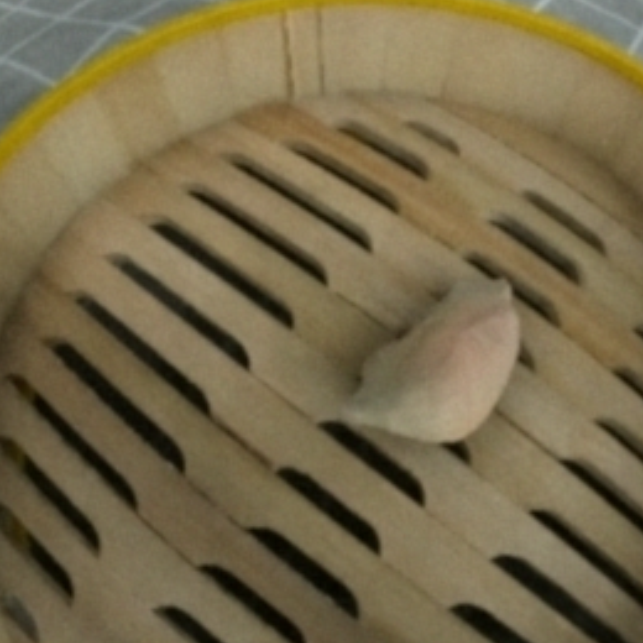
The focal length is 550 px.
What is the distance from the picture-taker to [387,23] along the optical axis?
134 mm

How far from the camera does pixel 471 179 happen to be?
0.473 feet

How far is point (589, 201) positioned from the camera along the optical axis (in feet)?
0.465

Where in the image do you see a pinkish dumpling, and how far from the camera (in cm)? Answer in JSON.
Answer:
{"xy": [476, 342], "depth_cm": 10.3}

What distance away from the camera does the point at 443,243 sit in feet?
0.447

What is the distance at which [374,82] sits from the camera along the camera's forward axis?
155mm

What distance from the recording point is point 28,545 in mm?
129

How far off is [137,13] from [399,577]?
0.251m

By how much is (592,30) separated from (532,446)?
21.1 centimetres

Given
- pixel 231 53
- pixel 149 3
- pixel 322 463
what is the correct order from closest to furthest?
pixel 322 463 → pixel 231 53 → pixel 149 3

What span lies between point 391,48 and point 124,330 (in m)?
0.112

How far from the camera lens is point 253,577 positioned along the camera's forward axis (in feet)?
0.346

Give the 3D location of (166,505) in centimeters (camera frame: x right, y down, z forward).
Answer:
(-3.4, 4.0, 11.2)

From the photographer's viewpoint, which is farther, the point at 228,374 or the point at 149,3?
the point at 149,3

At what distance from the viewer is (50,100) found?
4.36 inches

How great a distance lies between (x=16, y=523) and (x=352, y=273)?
0.113 meters

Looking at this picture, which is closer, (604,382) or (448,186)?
(604,382)

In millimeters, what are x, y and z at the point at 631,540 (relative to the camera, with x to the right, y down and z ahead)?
(72, 48, 104)
